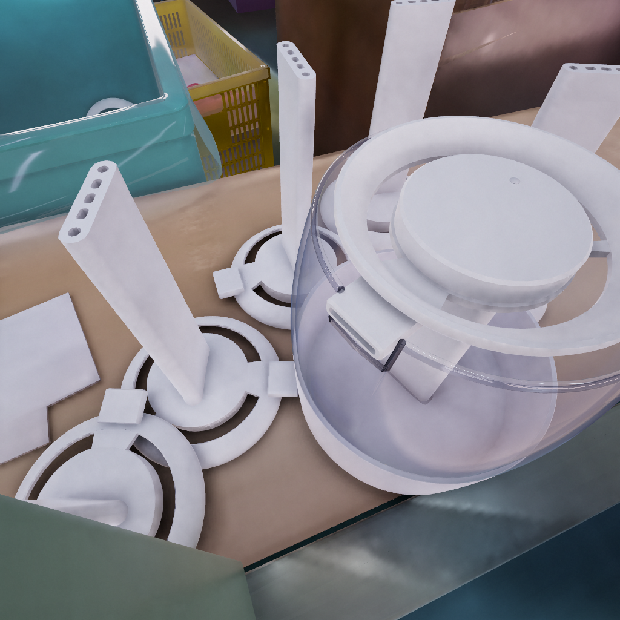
From the look of it, the standing white fitting at (x=275, y=250) is 32.8cm from the camera.
From the look of it, pixel (x=97, y=591) is 6.2cm from the camera.
From the look of it, pixel (x=268, y=558) is 23.1cm from the camera.
